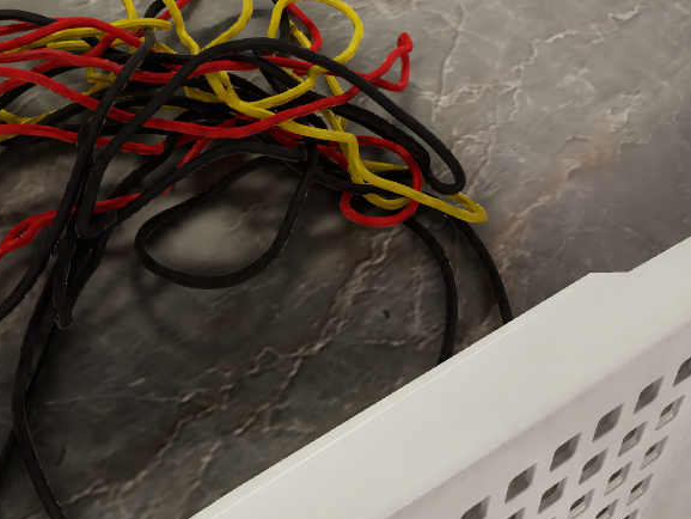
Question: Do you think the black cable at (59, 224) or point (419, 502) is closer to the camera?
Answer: point (419, 502)

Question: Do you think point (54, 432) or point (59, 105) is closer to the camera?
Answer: point (54, 432)

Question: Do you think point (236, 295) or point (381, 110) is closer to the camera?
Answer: point (236, 295)

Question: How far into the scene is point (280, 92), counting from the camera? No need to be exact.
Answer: 30 cm

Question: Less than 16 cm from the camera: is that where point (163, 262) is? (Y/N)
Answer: N

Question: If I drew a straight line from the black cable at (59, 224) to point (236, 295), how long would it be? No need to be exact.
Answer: 6 cm

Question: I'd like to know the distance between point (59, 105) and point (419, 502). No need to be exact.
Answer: 20 cm

